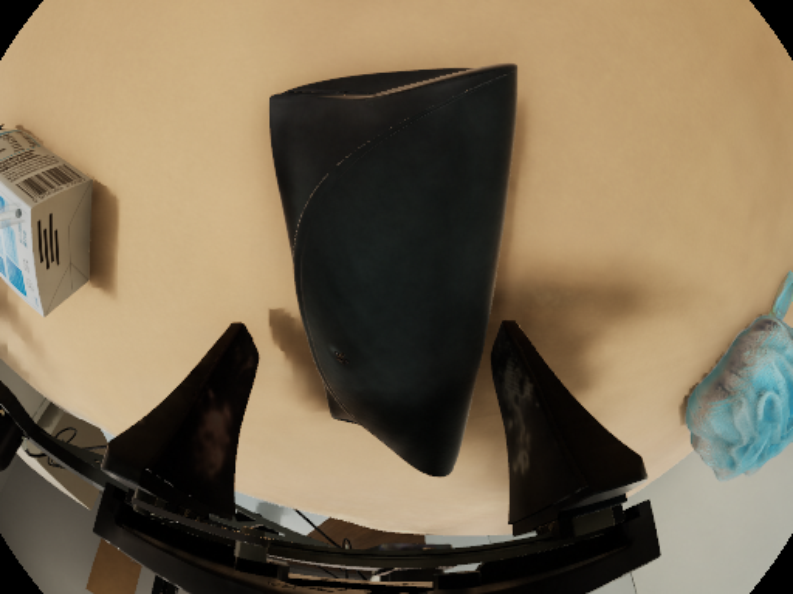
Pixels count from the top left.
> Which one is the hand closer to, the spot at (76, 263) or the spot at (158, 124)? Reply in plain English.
The spot at (158, 124).
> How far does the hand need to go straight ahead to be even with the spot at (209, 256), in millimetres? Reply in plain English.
Looks like 21 mm.
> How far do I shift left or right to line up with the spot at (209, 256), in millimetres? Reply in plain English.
That's 68 mm left.
